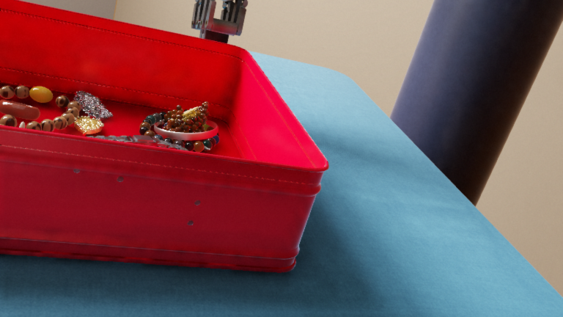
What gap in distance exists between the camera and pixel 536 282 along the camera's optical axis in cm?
44.7

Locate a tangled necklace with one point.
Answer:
[90, 103]

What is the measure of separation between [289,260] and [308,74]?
45.8 centimetres

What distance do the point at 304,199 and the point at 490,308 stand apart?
0.151 metres

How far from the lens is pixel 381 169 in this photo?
0.562 metres

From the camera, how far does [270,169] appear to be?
1.083 feet

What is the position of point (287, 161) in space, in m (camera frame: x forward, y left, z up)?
(0.406, -0.004, -0.002)

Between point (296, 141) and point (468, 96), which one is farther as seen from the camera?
point (468, 96)

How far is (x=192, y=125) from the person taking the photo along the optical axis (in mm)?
478

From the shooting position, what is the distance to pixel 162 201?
0.321 metres

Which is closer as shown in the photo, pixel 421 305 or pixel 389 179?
pixel 421 305

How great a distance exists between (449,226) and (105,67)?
310 mm

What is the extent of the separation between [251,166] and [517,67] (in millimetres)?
626

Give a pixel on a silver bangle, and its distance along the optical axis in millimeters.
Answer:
[203, 134], 472 millimeters

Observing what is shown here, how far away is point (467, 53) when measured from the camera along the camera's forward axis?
2.744ft

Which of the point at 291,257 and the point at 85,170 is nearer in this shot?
the point at 85,170

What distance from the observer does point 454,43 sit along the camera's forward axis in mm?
844

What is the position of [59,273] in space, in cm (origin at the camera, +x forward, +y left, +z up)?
(30.8, 11.2, -5.8)

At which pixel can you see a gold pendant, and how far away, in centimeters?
(89, 128), 45.1 centimeters

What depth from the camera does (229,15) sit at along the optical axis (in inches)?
22.38

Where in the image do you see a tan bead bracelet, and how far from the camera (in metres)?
(72, 107), 0.461 metres

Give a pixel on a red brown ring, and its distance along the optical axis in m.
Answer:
(28, 114), 0.424 m
